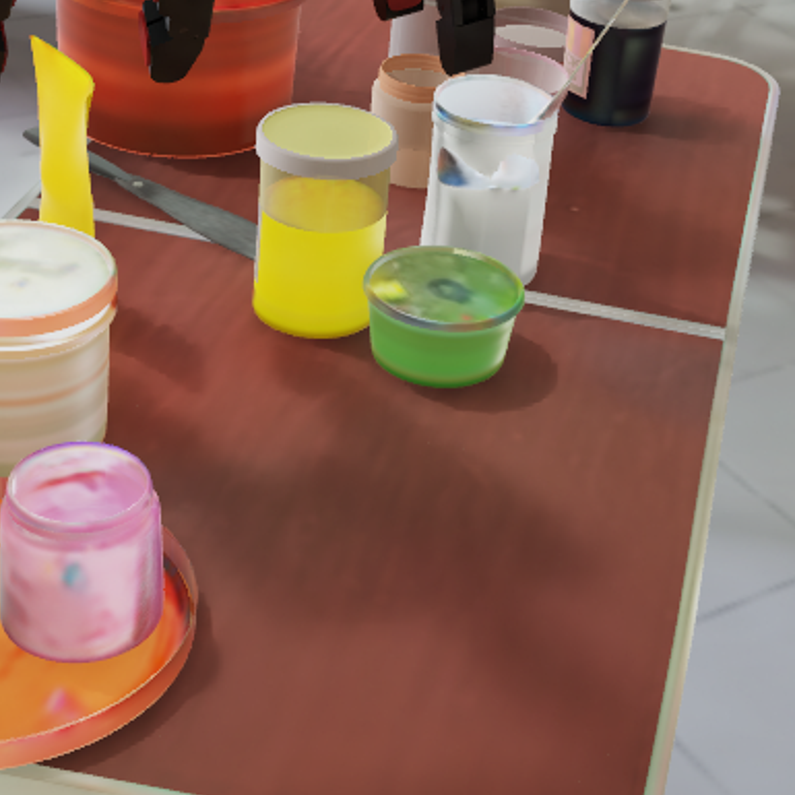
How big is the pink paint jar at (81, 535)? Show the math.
Real span ≈ 12.7 cm
Edge pixels: (81, 441), (81, 662)
Span in the image = 662 − 441 = 221 px
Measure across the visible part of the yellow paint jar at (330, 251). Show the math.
Real span ≈ 9.3 cm
Edge pixels: (256, 247), (381, 255)
Span in the image = √((381 − 256)² + (255 − 247)²) = 125 px
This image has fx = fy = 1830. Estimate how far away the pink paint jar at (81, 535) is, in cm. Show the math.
Distance from the camera = focal length × real span / span in the image = 1830 × 12.7 / 221 = 105.2 cm
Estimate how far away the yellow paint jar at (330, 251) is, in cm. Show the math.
Distance from the camera = focal length × real span / span in the image = 1830 × 9.3 / 125 = 136.2 cm
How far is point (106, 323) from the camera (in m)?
1.169
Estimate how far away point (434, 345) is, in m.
1.328
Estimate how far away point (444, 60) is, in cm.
155.2
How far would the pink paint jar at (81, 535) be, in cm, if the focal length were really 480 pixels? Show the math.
Distance from the camera = focal length × real span / span in the image = 480 × 12.7 / 221 = 27.6 cm
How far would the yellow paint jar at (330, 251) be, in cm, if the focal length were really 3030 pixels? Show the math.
Distance from the camera = focal length × real span / span in the image = 3030 × 9.3 / 125 = 225.4 cm
